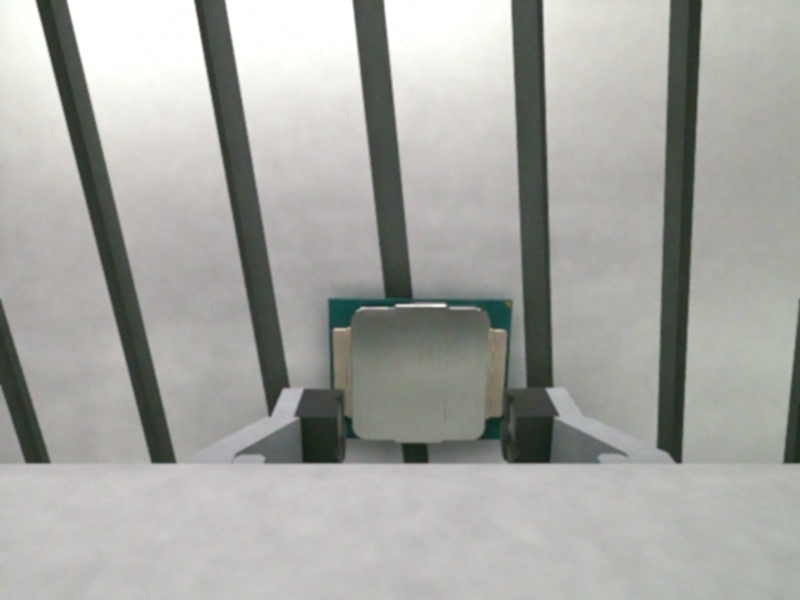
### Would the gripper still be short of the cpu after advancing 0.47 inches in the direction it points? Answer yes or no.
Yes

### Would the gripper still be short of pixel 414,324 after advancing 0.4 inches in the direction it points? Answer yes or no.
Yes

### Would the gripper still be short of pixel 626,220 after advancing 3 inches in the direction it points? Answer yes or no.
No

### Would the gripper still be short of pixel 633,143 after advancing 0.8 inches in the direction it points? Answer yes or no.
Yes

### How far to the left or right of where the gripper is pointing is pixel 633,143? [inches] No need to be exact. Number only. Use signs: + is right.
2

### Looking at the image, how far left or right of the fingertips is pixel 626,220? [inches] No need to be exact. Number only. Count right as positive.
2

